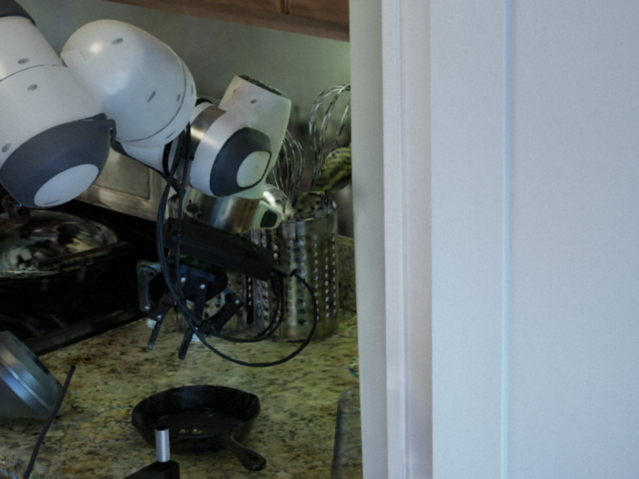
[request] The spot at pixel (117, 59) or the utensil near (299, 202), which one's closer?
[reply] spot at pixel (117, 59)
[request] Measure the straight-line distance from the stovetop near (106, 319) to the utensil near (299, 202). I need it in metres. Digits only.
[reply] 0.35
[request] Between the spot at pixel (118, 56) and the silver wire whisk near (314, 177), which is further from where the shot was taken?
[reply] silver wire whisk near (314, 177)
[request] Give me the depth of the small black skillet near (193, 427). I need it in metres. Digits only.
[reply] 2.31
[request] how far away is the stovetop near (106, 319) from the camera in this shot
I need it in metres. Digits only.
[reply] 2.65
